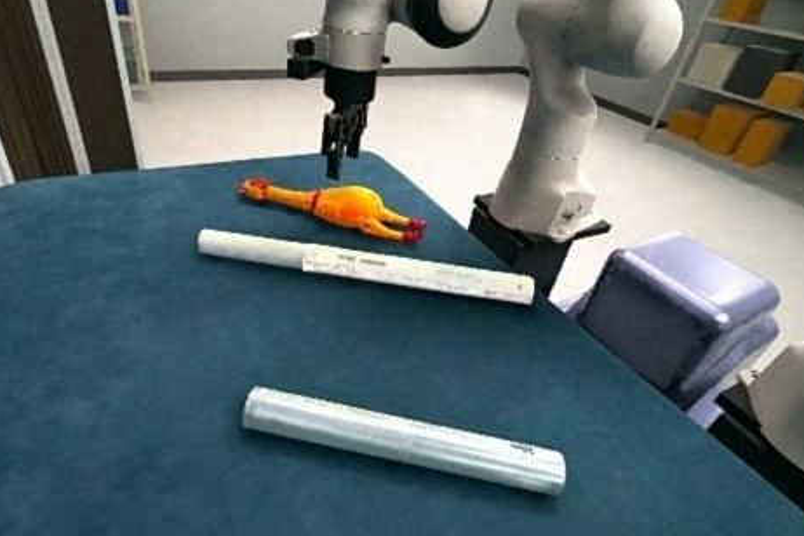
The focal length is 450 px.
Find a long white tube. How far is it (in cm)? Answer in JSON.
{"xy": [514, 284], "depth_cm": 63.9}
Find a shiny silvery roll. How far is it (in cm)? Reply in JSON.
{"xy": [326, 432], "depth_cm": 42.3}
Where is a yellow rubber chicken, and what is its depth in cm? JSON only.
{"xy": [338, 204], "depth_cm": 74.2}
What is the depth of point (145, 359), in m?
0.499
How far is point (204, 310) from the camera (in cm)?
57.1
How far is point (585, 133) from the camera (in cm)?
72.9
